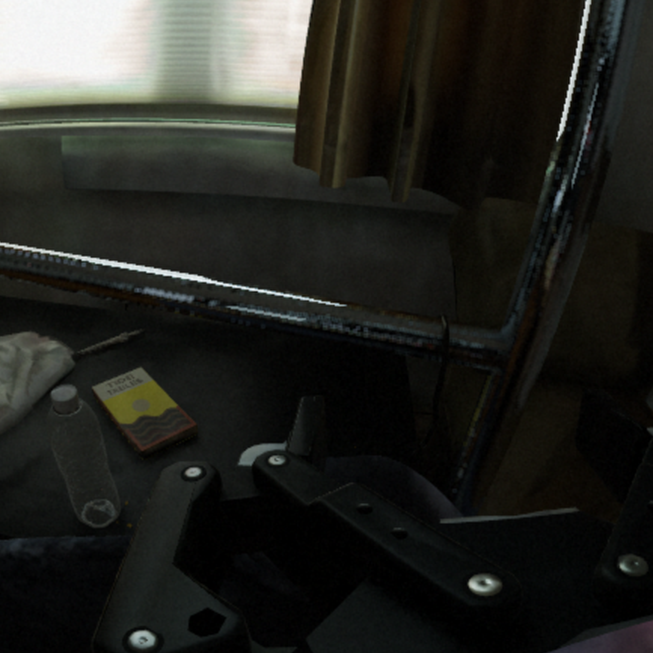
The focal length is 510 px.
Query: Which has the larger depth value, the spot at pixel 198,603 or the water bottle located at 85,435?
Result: The water bottle located at 85,435
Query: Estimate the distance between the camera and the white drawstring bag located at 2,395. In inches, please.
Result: 26.6 in
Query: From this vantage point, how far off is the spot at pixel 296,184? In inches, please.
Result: 45.1 in
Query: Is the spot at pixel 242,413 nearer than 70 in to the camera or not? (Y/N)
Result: Y
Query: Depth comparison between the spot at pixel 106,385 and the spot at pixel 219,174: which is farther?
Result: The spot at pixel 219,174
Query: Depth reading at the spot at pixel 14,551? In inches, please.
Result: 7.2 in
